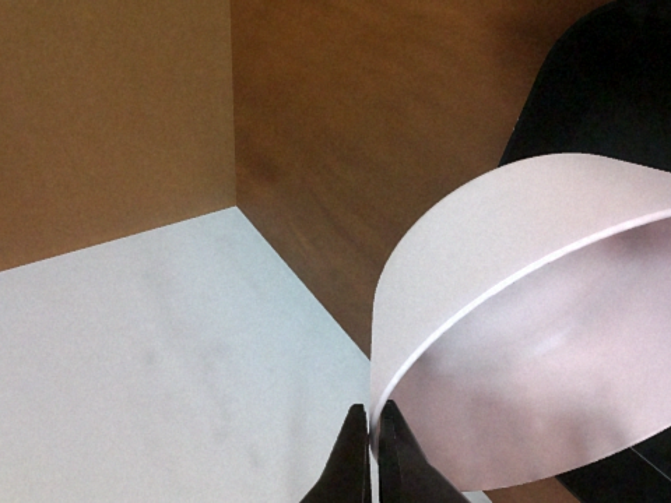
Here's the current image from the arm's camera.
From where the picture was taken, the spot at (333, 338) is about thirty-eight centimetres away.
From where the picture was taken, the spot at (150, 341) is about thirty-five centimetres away.
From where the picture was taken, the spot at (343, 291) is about thirty-six centimetres away.
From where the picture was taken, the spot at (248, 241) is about forty-six centimetres away.
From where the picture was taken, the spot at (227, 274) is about forty-two centimetres away.
